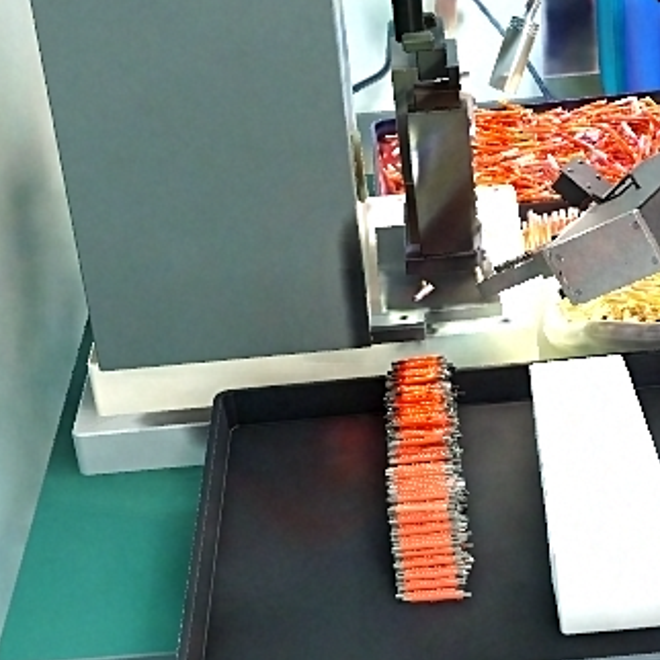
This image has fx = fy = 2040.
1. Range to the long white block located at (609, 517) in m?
1.17 m
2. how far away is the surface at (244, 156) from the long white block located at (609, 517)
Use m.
0.37 m
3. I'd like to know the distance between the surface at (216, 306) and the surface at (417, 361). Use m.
0.14 m
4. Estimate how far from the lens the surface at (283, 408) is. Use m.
1.42 m
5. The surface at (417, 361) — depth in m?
1.40 m
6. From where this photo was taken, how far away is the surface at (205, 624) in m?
1.22 m
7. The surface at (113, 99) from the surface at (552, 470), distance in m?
0.38 m
